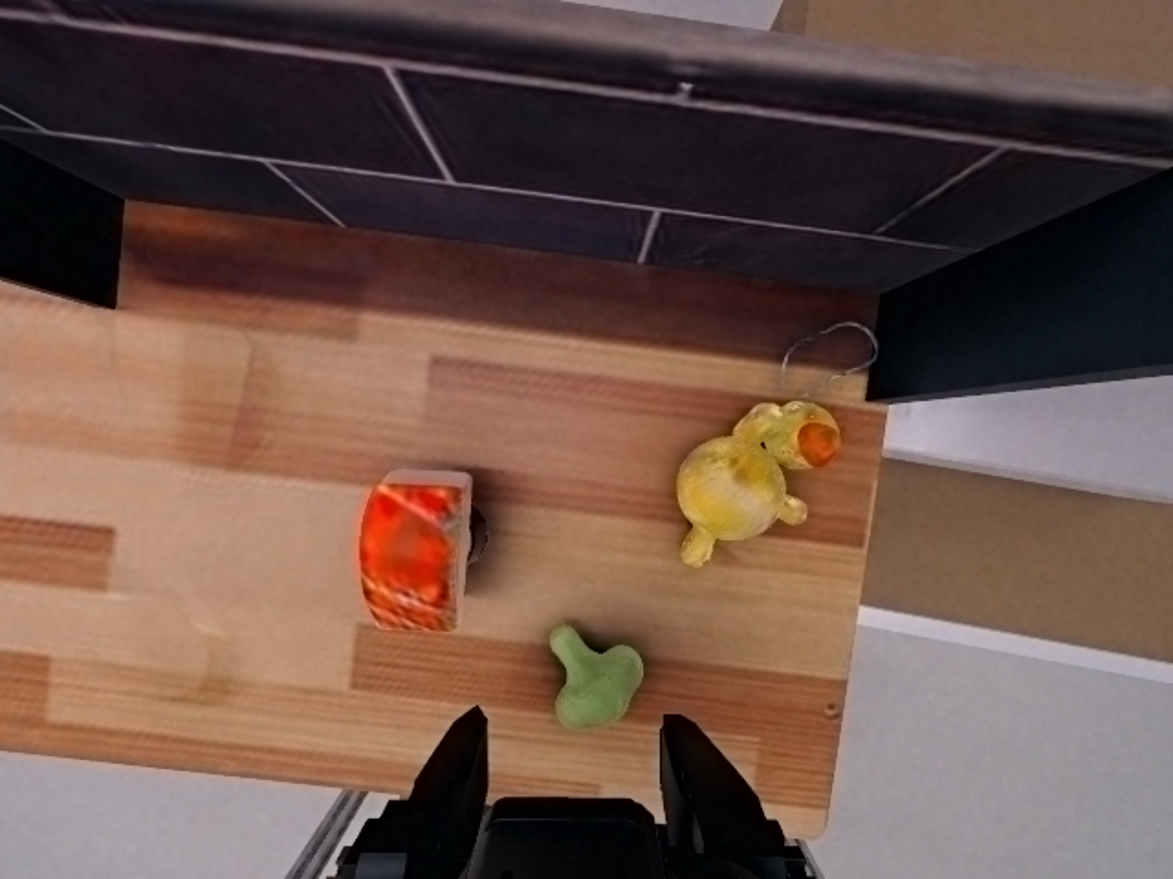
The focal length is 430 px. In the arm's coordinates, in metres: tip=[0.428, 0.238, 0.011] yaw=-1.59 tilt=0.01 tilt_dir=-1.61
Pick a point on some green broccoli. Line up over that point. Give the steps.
Green broccoli: at (598, 674)
Spot straight below the gripper: (576, 662)
Error right in the picture ≈ 0.009 m
Error up in the picture ≈ -0.004 m
Picture right, in the arm's axes = (cos(yaw), sin(yaw)) = (cos(-1.59), sin(-1.59)) = (-0.019, -1.000)
Picture up, in the arm's axes = (-sin(yaw), cos(yaw)) = (1.000, -0.019)
Move = error right · picture right + error up · picture up = 0.009 · (-0.019, -1.000) + (-0.004) · (1.000, -0.019) = (-0.004, -0.009) m
Target = tip + move = (0.428, 0.238) + (-0.004, -0.009) = (0.424, 0.229) m
Distance to move = √((-0.004)² + (-0.009)²) = 0.010 m
Lined up already (within 0.02 m)? 0.010 < 0.02, so yes
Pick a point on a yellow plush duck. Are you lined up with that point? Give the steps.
Yellow plush duck: at (737, 475)
Spot straight below the gripper: (576, 662)
Error right in the picture ≈ 0.057 m
Error up in the picture ≈ 0.080 m
Picture right, in the arm's axes = (cos(yaw), sin(yaw)) = (cos(-1.59), sin(-1.59)) = (-0.019, -1.000)
Picture up, in the arm's axes = (-sin(yaw), cos(yaw)) = (1.000, -0.019)
Move = error right · picture right + error up · picture up = 0.057 · (-0.019, -1.000) + 0.080 · (1.000, -0.019) = (0.079, -0.059) m
Target = tip + move = (0.428, 0.238) + (0.079, -0.059) = (0.507, 0.179) m
Distance to move = √(0.079² + (-0.059)²) = 0.099 m
Lined up (within 0.02 m)? 0.099 ≥ 0.02, so no
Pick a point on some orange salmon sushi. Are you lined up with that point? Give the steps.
Orange salmon sushi: at (418, 510)
Spot straight below the gripper: (576, 662)
Error right in the picture ≈ -0.050 m
Error up in the picture ≈ 0.070 m
Picture right, in the arm's axes = (cos(yaw), sin(yaw)) = (cos(-1.59), sin(-1.59)) = (-0.019, -1.000)
Picture up, in the arm's axes = (-sin(yaw), cos(yaw)) = (1.000, -0.019)
Move = error right · picture right + error up · picture up = -0.050 · (-0.019, -1.000) + 0.070 · (1.000, -0.019) = (0.071, 0.049) m
Target = tip + move = (0.428, 0.238) + (0.071, 0.049) = (0.499, 0.287) m
Distance to move = √(0.071² + 0.049²) = 0.086 m
Lined up (within 0.02 m)? 0.086 ≥ 0.02, so no
